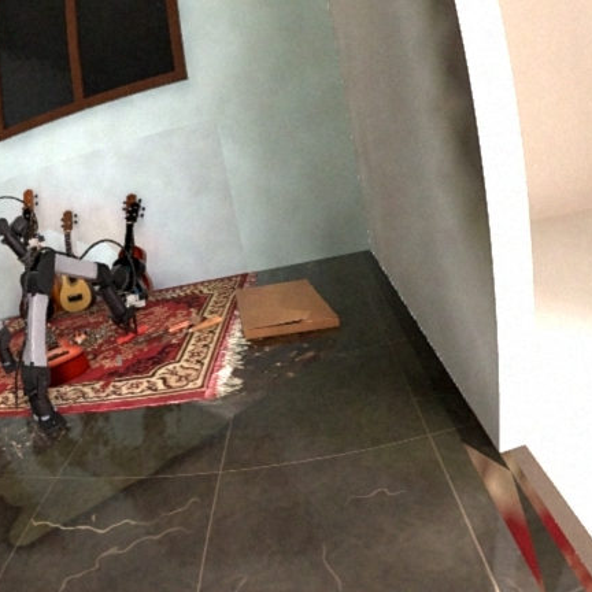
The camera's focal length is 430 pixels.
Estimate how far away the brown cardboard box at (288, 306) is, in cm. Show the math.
True span ≈ 29.8 cm
Edges: (238, 314), (324, 302)
Span in pixels = √((324 − 238)² + (314 − 302)²) = 87 px
Distance from the camera = focal length × true span / span in pixels = 430 × 29.8 / 87 = 147.3 cm
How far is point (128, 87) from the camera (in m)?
1.740
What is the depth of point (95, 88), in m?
1.736
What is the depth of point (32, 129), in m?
1.731
